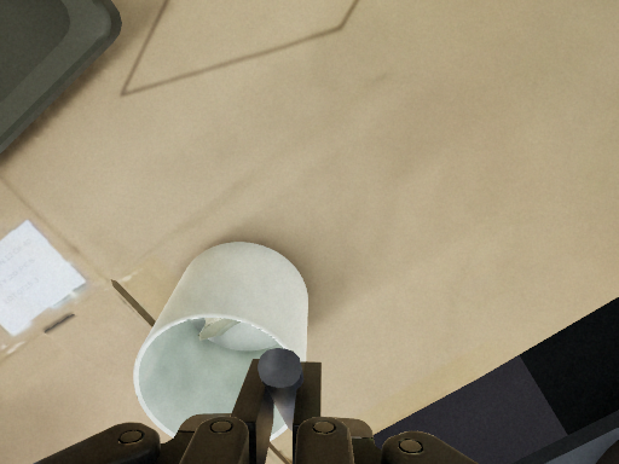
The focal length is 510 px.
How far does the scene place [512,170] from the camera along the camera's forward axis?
0.973 feet

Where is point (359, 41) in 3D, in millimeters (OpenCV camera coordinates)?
(27, -101, 272)

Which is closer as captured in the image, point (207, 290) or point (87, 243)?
point (207, 290)

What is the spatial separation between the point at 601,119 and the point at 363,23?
14.2cm

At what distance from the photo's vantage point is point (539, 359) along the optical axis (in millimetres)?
500

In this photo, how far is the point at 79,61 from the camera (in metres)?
0.207

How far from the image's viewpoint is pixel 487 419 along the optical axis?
129.7 centimetres

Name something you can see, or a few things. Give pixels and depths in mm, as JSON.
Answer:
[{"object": "dark cylindrical rod", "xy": [282, 371], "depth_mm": 131}]

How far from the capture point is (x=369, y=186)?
0.302 m

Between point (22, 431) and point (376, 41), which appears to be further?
point (22, 431)

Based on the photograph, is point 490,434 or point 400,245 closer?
point 400,245

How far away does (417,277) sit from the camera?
32.3 cm

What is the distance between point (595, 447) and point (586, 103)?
0.761ft

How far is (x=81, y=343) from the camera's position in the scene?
13.64 inches

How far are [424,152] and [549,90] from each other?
7.3 cm

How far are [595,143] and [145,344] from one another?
263 mm

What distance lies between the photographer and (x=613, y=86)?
27.8 cm

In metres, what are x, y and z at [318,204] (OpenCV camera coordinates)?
(0.005, -0.016, 0.306)
